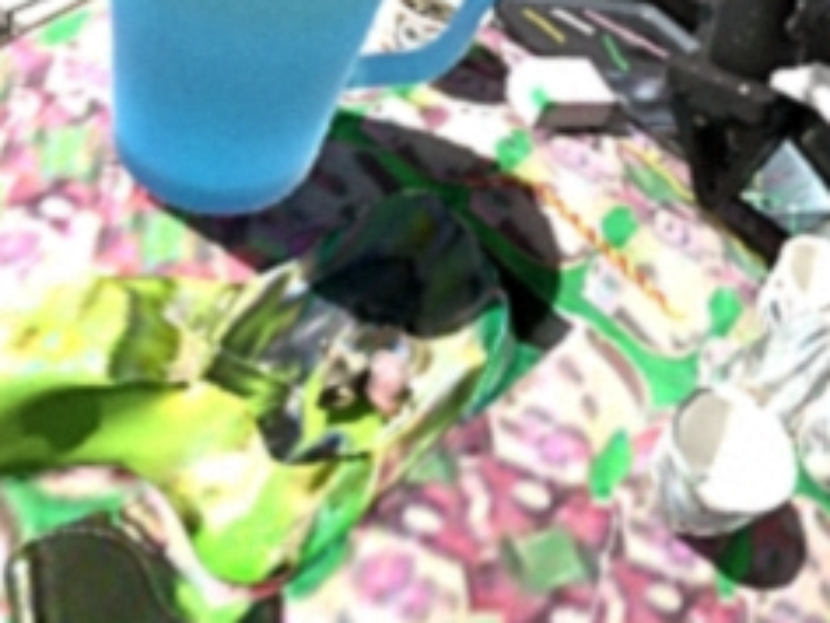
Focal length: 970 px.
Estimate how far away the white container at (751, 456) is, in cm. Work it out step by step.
True size ≈ 6.6 cm
Edges: (686, 395), (745, 524)
Size in the image = √((745 − 686)² + (524 − 395)²) = 142 px
Distance from the camera = focal length × true size ÷ size in the image = 970 × 6.6 ÷ 142 = 45.1 cm
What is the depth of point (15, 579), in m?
0.342
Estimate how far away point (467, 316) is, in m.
0.469
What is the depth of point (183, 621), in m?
0.361
